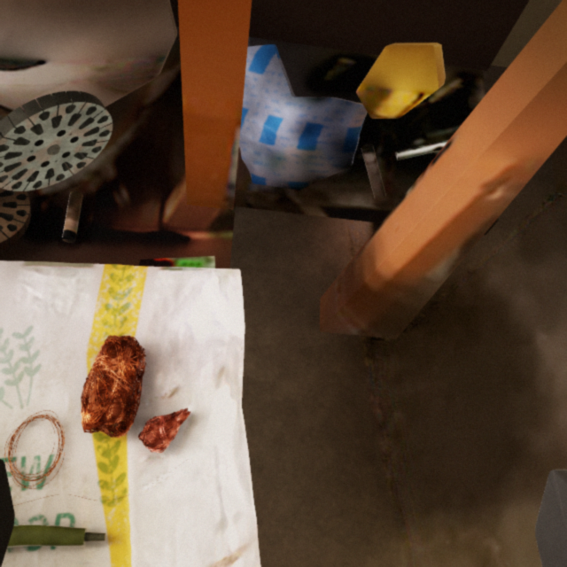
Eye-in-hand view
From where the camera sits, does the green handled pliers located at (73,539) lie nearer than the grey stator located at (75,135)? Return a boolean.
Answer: True
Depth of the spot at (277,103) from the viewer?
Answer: 29.6 inches.
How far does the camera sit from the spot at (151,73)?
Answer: 28.9 inches.
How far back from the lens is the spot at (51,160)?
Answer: 26.8 inches.
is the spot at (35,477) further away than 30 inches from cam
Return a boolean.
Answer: False
